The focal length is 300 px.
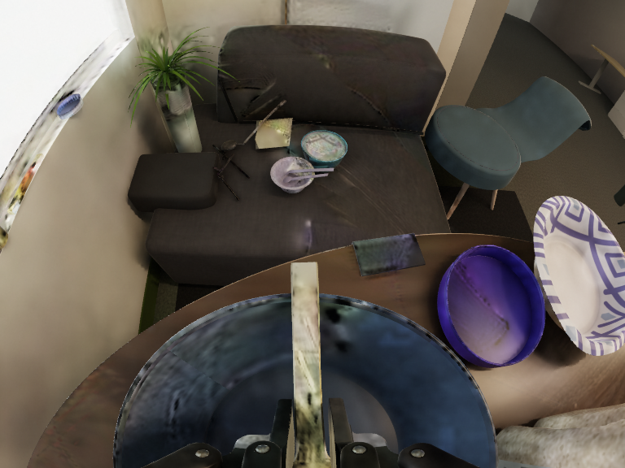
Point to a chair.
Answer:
(539,112)

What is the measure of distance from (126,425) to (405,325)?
0.450ft

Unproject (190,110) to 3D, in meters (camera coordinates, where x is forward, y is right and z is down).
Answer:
(0.977, -0.441, -0.447)

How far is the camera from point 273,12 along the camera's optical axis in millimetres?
1155

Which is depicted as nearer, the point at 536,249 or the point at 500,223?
the point at 536,249

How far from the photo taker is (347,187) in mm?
1104

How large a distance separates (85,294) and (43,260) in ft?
0.69

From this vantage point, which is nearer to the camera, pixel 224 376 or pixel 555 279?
pixel 224 376

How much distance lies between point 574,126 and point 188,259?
2.01 metres

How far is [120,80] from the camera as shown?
0.85 metres

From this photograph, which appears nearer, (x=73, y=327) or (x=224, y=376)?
(x=224, y=376)

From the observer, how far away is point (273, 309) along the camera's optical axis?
137mm

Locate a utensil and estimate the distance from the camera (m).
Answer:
[303, 362], 0.121 m

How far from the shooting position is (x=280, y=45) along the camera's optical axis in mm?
975

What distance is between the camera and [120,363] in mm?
165

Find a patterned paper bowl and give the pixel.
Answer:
[588, 317]

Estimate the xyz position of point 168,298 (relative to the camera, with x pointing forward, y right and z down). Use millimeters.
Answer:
(1250, -657, 294)

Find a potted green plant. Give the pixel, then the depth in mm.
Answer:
(180,122), 969 mm

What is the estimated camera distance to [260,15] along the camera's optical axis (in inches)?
45.71

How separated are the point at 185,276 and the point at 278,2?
1.29 m

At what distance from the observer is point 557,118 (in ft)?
3.99
